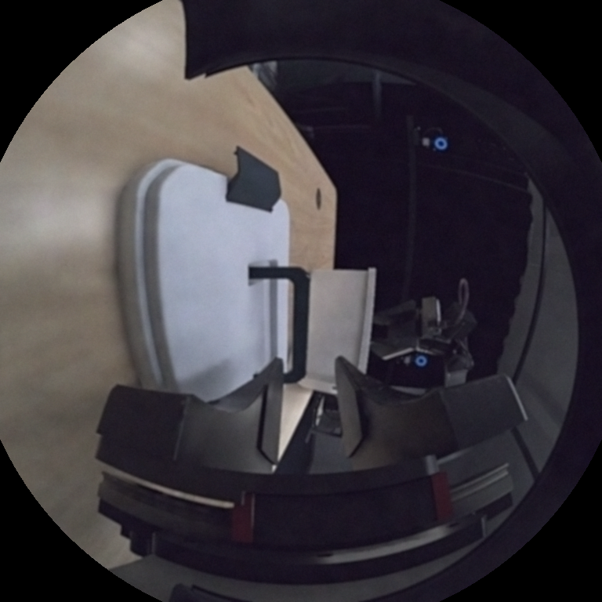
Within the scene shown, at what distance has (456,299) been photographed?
5.006 feet

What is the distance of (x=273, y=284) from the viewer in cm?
22.5

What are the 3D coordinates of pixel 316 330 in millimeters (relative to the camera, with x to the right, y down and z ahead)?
(26, 49, 380)

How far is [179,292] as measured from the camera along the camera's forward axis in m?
0.10

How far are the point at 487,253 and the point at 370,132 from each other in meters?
1.21

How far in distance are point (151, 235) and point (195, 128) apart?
9.5cm

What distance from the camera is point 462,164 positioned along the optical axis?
3.917 ft

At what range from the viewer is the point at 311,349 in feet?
1.20

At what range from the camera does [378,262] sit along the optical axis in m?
1.63

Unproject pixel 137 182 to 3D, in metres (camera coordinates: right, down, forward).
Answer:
(-0.076, -0.055, 0.077)

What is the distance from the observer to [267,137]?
21.2 centimetres

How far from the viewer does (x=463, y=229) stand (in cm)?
133.7

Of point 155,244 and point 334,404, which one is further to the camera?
point 334,404

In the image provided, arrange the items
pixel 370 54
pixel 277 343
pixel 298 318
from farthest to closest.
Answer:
pixel 277 343
pixel 298 318
pixel 370 54

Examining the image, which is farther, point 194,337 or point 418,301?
point 418,301

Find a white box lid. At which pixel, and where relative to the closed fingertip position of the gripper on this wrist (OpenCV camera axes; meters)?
[174, 245], offset (-0.064, -0.060, -0.046)

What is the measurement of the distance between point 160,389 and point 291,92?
2.00 m

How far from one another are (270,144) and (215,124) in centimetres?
10.4
